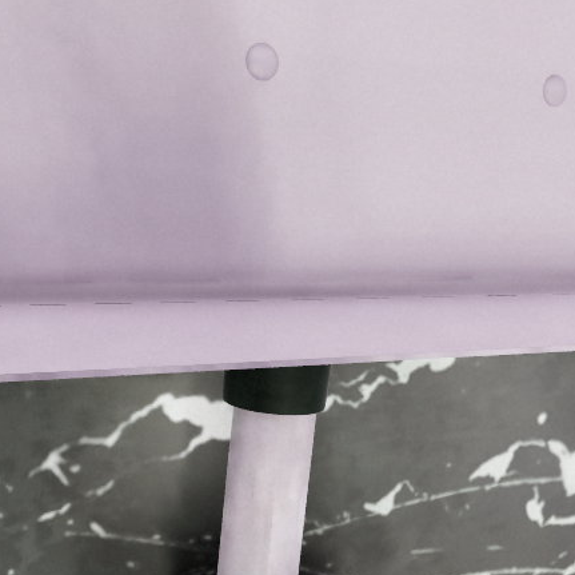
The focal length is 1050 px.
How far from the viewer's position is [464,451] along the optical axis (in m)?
0.290

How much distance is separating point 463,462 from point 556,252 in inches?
3.77

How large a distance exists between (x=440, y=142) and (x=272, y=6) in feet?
0.131

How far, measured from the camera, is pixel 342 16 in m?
0.189

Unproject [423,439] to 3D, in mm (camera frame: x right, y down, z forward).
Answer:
(38, 42, 286)

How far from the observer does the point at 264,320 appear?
0.559 feet

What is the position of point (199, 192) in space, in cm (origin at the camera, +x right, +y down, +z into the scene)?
(-1.4, -1.5, 18.1)

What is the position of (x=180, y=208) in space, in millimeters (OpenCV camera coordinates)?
(-17, -13, 180)

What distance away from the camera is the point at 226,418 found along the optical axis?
0.273m

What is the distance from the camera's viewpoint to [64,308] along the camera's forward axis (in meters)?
0.168

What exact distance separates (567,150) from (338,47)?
0.178 ft

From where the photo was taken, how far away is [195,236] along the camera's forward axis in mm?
182

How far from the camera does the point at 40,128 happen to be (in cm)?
17.0

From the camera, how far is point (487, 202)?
205mm

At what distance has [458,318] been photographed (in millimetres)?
183
